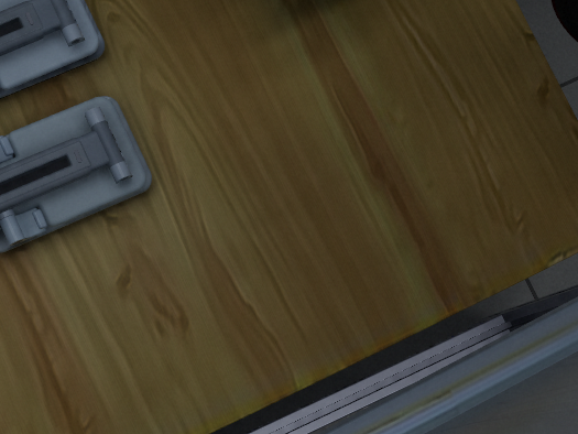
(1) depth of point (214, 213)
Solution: 80.7 cm
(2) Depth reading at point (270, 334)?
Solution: 79.9 cm
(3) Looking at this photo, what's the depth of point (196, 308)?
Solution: 79.3 cm
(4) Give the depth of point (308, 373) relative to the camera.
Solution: 79.9 cm
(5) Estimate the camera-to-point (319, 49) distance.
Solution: 84.3 cm
